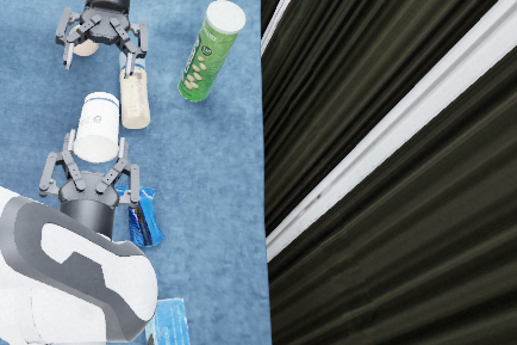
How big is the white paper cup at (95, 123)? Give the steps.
True span ≈ 10.5 cm
Endpoints: (95, 92), (95, 162)
Span in the image = 162 − 92 = 70 px
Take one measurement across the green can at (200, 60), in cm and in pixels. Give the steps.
True span ≈ 6.5 cm
Endpoints: (189, 55), (220, 69)
Span in the image = √((220 − 189)² + (69 − 55)²) = 34 px
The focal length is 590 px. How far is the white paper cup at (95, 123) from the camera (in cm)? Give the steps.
Depth = focal length × true span ÷ span in the image = 590 × 10.5 ÷ 70 = 88.5 cm
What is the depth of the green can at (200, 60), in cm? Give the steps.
Depth = focal length × true span ÷ span in the image = 590 × 6.5 ÷ 34 = 112.8 cm
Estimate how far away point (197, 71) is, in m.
1.131
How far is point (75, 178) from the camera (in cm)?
80.5
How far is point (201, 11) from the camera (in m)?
1.354
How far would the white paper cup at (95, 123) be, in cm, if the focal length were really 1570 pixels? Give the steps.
Depth = focal length × true span ÷ span in the image = 1570 × 10.5 ÷ 70 = 235.5 cm
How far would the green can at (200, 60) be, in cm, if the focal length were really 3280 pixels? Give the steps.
Depth = focal length × true span ÷ span in the image = 3280 × 6.5 ÷ 34 = 627.1 cm
